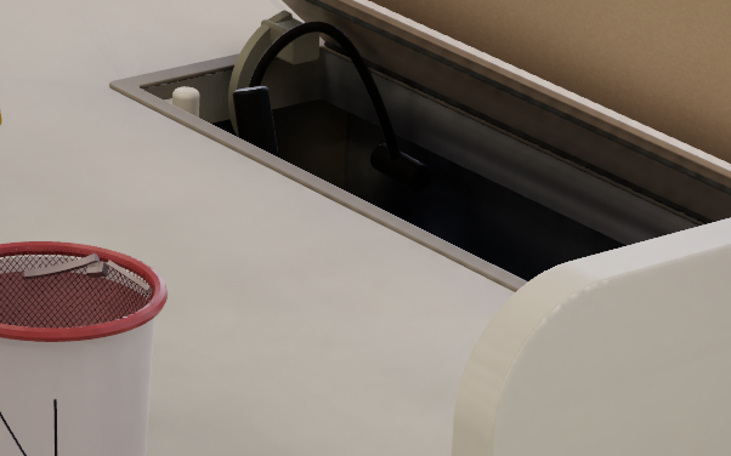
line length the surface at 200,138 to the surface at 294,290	0.2m
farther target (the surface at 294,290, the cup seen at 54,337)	the surface at 294,290
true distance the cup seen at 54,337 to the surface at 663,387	0.3m
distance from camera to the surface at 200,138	2.2m
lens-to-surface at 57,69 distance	2.3m
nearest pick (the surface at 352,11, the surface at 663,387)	the surface at 663,387
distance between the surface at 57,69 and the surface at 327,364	0.4m
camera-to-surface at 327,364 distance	2.0m
